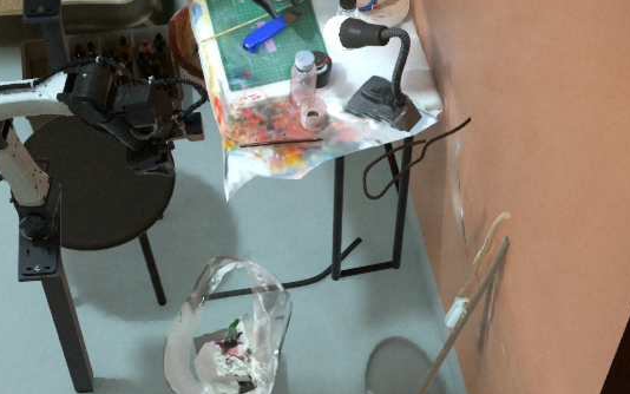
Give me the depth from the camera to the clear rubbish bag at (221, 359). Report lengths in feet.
11.7 ft.

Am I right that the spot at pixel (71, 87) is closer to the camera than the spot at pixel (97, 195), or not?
Yes.

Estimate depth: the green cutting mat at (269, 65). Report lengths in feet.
10.9 ft.

